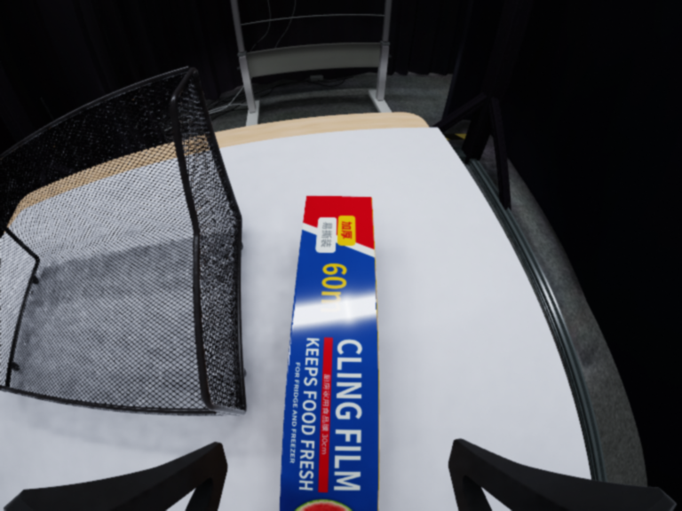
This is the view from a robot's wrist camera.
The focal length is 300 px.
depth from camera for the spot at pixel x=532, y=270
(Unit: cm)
Approximately 96.3 centimetres.

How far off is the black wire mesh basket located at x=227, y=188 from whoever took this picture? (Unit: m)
Approximately 0.225 metres.

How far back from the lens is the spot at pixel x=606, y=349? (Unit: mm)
Approximately 800 millimetres.

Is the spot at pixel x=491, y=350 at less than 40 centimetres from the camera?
Yes.

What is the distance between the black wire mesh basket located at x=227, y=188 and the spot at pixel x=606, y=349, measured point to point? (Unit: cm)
Approximately 135.0 centimetres.

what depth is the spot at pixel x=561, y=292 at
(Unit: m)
Approximately 0.945 metres.

